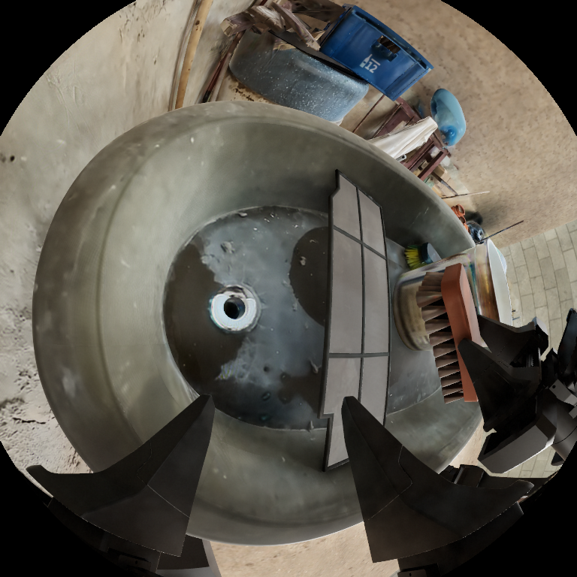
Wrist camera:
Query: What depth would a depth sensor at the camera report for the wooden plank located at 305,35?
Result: The wooden plank located at 305,35 sits about 24.0 centimeters away.
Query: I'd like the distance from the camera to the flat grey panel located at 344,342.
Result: Maybe 23.8 centimeters.
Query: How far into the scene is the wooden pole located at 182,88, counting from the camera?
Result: The camera is 35.2 centimeters from the wooden pole located at 182,88.
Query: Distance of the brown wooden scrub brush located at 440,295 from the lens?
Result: Its depth is about 15.3 centimeters.
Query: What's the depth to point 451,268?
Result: 16.2 centimeters, roughly.
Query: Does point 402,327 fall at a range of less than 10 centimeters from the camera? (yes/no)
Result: No.
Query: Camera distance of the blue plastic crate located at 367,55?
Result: Roughly 46.4 centimeters.
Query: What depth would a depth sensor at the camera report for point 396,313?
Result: About 36.5 centimeters.
